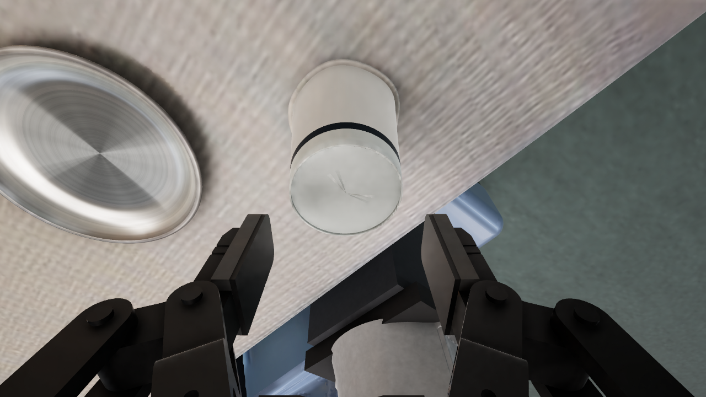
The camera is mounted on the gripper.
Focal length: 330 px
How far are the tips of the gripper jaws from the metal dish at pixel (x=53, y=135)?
Approximately 21.4 cm.

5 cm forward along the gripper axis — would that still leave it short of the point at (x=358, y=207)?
no

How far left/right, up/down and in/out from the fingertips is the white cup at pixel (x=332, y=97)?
0.8 cm left, 3.9 cm up and 6.4 cm forward in the hand's frame.

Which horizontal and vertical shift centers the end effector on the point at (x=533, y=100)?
Correction is 11.6 cm right and 2.8 cm up.

